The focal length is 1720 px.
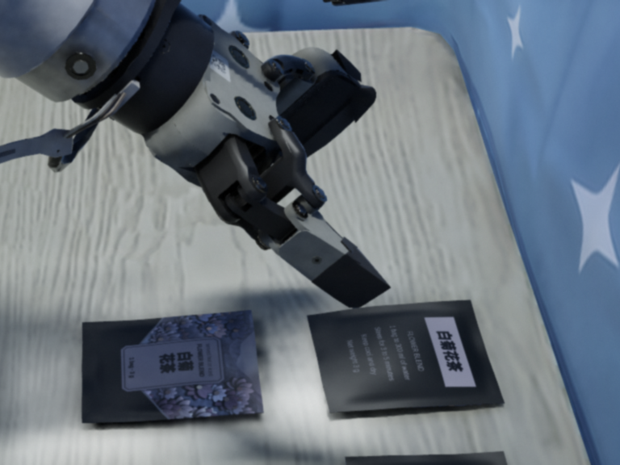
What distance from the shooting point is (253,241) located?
3.158ft

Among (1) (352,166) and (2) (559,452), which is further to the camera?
(1) (352,166)

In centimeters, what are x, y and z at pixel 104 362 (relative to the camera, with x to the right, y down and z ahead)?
(-10.5, 6.6, 87.7)

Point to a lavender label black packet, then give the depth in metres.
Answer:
[458, 373], 0.877 metres

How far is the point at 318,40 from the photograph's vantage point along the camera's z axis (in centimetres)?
113.0

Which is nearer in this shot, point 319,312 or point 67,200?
point 319,312

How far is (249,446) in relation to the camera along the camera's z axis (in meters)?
0.837

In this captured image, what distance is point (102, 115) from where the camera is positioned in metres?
0.704

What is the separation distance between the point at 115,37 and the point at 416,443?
27.1 centimetres

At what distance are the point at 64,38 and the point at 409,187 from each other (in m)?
0.367

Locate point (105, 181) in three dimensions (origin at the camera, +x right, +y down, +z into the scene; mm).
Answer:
(-119, -30, 1002)

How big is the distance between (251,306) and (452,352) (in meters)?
0.111

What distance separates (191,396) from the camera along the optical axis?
0.854 m

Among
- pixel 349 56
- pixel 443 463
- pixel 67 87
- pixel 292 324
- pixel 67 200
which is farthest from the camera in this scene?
pixel 349 56

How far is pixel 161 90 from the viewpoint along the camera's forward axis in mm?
712

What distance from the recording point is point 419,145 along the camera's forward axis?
104.0 centimetres

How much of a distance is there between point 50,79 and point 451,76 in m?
0.451

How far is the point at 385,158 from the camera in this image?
3.375ft
